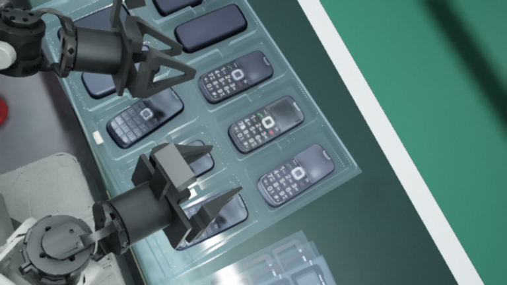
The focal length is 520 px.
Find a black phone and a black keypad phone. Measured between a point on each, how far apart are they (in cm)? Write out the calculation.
Black phone: at (139, 128), depth ≈ 78.5 cm
Black keypad phone: at (247, 140), depth ≈ 79.0 cm
Offset in the image plane ≈ 16.5 cm
Depth offset = 79.0 − 78.5 = 0.5 cm
Total distance = √(offset in the image plane² + depth offset²) = √(16.5² + 0.5²) = 16.5 cm
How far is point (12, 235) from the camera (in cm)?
51.4
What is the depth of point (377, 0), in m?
0.916
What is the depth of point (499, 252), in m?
0.777
